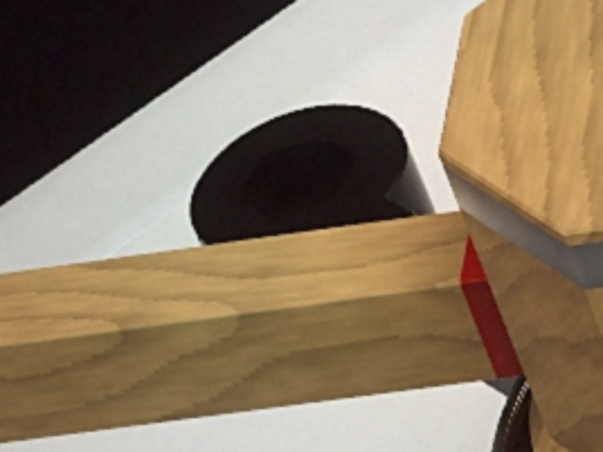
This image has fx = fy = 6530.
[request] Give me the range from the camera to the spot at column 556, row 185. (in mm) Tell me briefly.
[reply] I'd say 542 millimeters.
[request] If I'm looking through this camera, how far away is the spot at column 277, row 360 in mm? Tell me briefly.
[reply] 574 millimeters or so.
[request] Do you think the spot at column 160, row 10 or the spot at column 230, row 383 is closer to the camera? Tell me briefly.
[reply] The spot at column 230, row 383 is nearer.
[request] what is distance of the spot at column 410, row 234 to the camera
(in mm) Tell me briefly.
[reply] Approximately 572 millimeters.
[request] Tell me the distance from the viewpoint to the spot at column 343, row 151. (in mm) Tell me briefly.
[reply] Somewhere near 652 millimeters.
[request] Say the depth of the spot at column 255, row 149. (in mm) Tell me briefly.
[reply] Depth: 656 millimeters.
